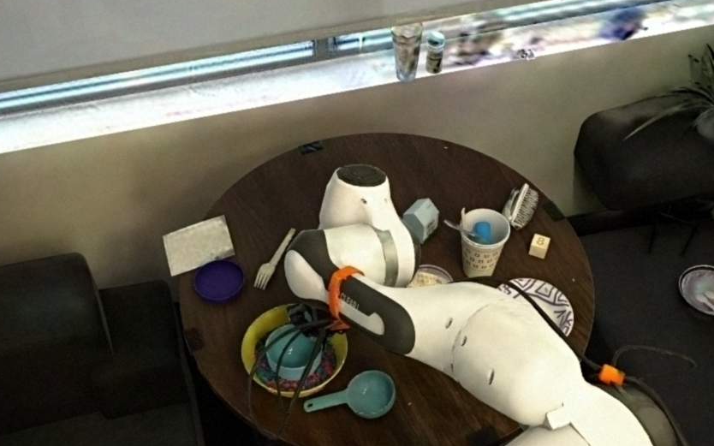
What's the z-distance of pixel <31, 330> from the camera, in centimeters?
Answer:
194 cm
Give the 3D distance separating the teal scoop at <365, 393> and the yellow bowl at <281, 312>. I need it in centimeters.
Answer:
20 cm
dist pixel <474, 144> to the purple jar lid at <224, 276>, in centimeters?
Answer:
118 cm
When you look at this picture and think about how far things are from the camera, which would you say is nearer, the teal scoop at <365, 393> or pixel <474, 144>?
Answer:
the teal scoop at <365, 393>
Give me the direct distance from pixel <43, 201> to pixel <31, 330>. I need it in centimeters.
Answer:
44 cm
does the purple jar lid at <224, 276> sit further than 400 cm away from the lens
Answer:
nope
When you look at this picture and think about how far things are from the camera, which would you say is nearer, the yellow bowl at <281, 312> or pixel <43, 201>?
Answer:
the yellow bowl at <281, 312>
